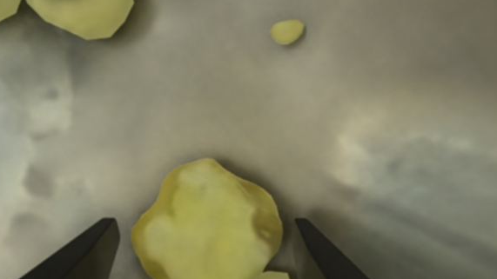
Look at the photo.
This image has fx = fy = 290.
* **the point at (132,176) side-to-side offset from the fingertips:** left by 28 mm
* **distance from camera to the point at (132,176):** 105 mm
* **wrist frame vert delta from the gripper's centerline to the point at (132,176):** up by 5 mm
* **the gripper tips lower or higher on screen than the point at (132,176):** lower
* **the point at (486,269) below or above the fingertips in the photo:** below
